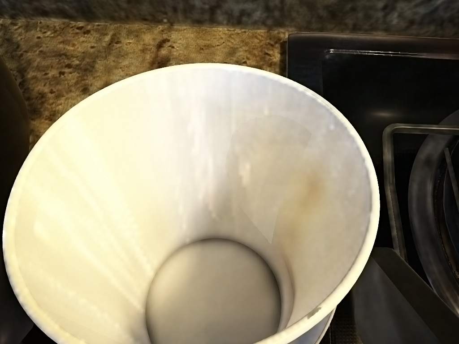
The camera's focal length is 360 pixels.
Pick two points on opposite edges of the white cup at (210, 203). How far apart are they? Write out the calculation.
Physical size ≈ 8.7 cm
Endpoints: (7, 203), (379, 203)
Apparent size = 379 - 7 = 372 px
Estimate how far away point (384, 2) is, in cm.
31.0
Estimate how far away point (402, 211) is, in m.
0.238
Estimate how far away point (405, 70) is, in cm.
29.8
